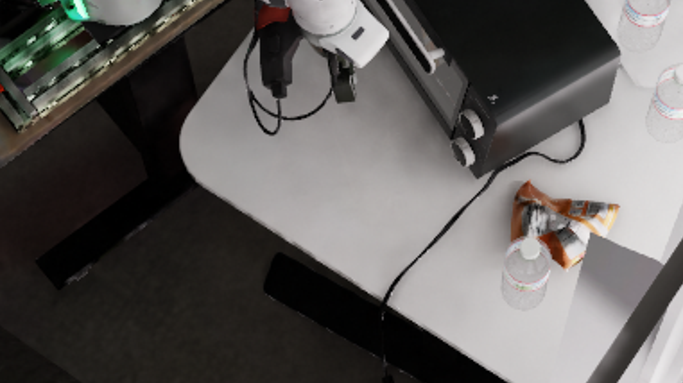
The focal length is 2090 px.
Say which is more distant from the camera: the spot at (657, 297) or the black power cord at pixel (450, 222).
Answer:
black power cord at pixel (450, 222)
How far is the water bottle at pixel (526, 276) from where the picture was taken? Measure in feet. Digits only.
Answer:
9.1
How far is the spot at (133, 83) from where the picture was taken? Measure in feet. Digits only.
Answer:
10.5
